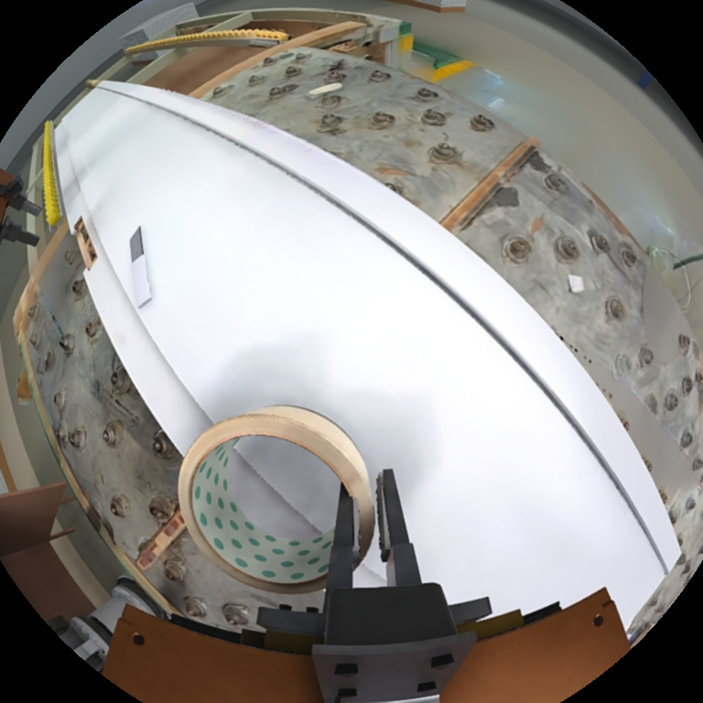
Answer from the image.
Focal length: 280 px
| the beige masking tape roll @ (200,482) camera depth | 11.3 centimeters |
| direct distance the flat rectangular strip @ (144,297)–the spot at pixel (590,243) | 52.4 centimeters |
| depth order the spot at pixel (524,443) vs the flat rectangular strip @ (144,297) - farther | the flat rectangular strip @ (144,297) |
